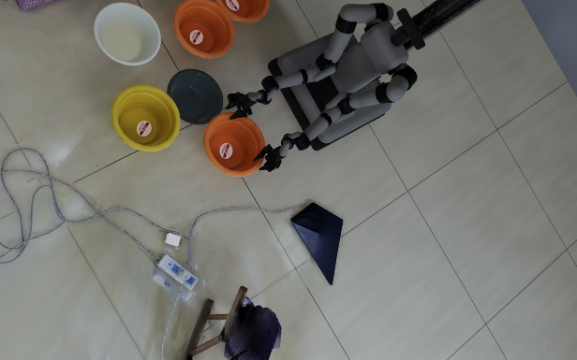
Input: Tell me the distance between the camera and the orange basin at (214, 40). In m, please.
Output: Close to 3.44 metres.
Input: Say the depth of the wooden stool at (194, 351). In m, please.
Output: Close to 2.95 metres.
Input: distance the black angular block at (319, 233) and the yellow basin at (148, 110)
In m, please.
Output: Roughly 0.97 metres in a straight line.
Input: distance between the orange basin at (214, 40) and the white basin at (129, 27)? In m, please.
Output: Around 0.41 metres, point to point.
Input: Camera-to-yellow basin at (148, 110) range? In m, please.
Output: Somewhere near 3.19 metres.
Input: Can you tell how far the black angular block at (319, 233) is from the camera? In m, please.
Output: About 3.41 metres.
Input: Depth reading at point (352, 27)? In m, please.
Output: Around 3.06 metres.
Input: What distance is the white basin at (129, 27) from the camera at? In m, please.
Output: Looks like 3.25 metres.
